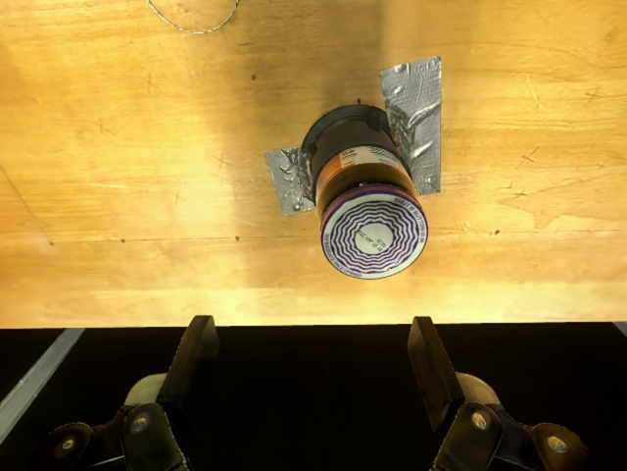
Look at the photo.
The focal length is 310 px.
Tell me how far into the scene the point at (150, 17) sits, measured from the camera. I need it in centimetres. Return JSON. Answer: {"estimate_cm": 24.0}
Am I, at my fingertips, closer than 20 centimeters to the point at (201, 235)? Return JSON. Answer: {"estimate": false}
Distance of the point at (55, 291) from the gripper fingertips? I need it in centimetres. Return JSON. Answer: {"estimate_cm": 43.0}
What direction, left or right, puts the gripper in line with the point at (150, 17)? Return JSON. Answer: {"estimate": "left"}
